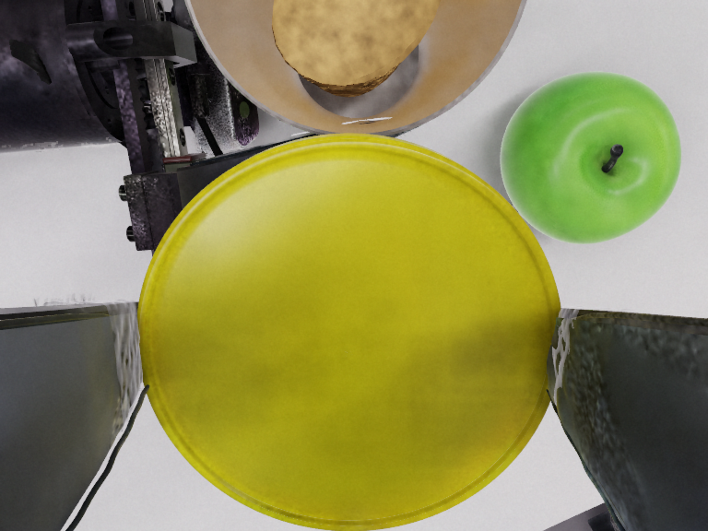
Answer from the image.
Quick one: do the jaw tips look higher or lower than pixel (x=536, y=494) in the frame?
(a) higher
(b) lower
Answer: (a)
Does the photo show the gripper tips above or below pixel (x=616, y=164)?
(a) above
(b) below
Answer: (b)
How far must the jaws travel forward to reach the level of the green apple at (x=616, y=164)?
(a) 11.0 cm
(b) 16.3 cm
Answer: (b)
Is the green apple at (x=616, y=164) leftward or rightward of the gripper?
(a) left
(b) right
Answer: (b)
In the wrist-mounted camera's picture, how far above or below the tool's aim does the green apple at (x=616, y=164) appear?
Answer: 0.7 cm up
